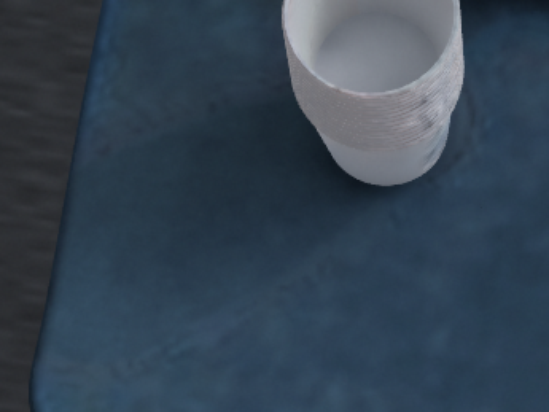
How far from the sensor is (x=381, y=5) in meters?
2.106

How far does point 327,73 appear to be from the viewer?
210.3cm

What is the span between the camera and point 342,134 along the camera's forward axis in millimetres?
2078

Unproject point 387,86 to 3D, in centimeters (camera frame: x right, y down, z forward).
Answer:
(4.9, -5.1, 209.9)

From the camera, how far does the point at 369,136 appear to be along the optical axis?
2.068 m

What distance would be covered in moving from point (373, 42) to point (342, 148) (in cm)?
4.8

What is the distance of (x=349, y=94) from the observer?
2.025m

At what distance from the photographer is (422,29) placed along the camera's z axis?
6.909 ft

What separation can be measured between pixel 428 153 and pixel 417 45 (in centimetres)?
5.4

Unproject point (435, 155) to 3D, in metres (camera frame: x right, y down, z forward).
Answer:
(0.071, -0.022, 2.146)

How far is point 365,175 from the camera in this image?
2146mm

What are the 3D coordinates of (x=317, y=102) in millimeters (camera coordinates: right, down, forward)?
(18, -44, 2057)

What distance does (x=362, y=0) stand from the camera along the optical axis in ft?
6.893

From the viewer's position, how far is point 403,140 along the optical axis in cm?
208.0

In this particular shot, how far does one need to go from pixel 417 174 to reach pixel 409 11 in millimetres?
87
